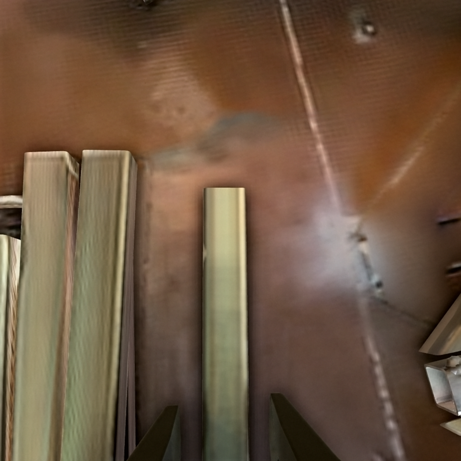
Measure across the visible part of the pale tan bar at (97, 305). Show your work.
Physical size ≈ 1.5 cm
Endpoints: (71, 304), (130, 307)
Apparent size = √((130 - 71)² + (307 - 304)²) = 59 px
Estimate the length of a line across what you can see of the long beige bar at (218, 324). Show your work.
Physical size ≈ 1.2 cm
Endpoints: (202, 324), (247, 324)
Apparent size = 247 - 202 = 45 px
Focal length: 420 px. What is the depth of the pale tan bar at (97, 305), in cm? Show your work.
Distance = focal length × physical size / apparent size = 420 × 1.5 / 59 = 10.7 cm
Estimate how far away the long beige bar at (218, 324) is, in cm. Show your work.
Distance = focal length × physical size / apparent size = 420 × 1.2 / 45 = 11.2 cm
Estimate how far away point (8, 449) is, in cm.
10.8
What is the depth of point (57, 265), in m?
0.112
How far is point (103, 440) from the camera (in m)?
0.093
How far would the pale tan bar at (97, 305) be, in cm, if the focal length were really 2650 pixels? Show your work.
Distance = focal length × physical size / apparent size = 2650 × 1.5 / 59 = 67.4 cm
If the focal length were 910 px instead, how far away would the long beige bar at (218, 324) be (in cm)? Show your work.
Distance = focal length × physical size / apparent size = 910 × 1.2 / 45 = 24.3 cm
